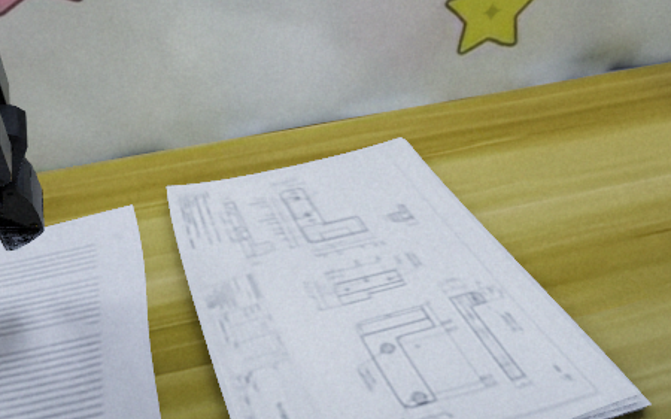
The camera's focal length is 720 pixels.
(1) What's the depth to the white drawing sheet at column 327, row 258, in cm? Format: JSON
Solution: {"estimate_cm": 50.5}
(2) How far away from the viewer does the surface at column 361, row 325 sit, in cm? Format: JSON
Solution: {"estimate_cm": 45.2}
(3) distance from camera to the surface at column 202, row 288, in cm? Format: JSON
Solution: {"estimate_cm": 48.0}
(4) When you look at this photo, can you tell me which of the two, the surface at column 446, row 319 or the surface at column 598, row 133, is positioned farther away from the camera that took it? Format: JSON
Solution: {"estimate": "surface at column 598, row 133"}
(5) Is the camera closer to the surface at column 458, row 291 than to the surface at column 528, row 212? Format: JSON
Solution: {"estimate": true}
